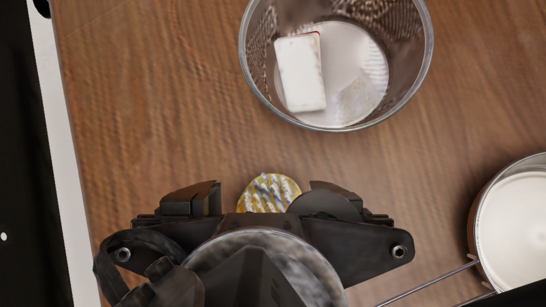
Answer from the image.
Estimate the camera's range to the surface at column 103, row 208.
Around 276 millimetres.
Estimate the camera's range to the surface at column 476, row 21.
Around 266 millimetres.
Estimate the camera's range to the surface at column 190, row 51.
Around 289 millimetres.
Estimate the camera's range to the surface at column 183, row 163.
Around 274 millimetres.
Estimate the camera's range to the surface at column 418, row 105.
Around 261 millimetres.
Estimate the camera's range to the surface at column 215, row 172.
Around 270 millimetres.
What's the camera's distance to the surface at column 473, row 51?
I'd estimate 263 millimetres.
